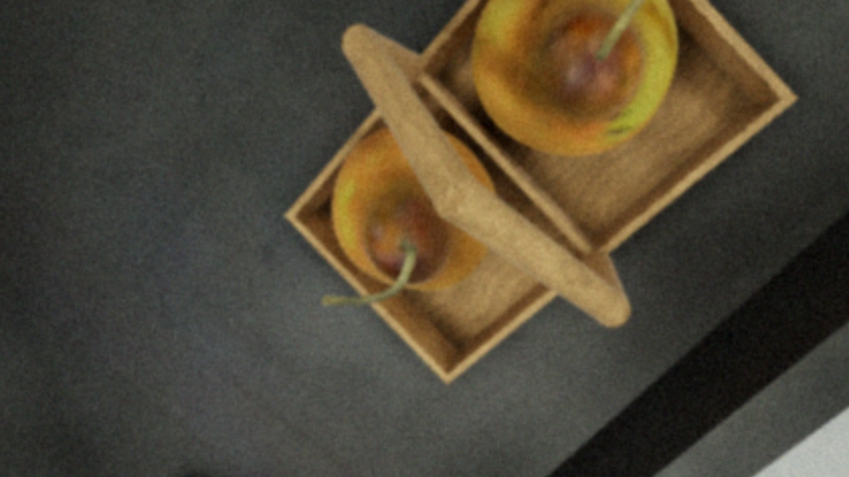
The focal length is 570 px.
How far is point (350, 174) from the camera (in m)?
0.241
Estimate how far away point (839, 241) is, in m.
0.236
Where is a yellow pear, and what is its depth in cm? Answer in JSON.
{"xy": [605, 59], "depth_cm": 17.4}
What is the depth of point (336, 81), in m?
0.291
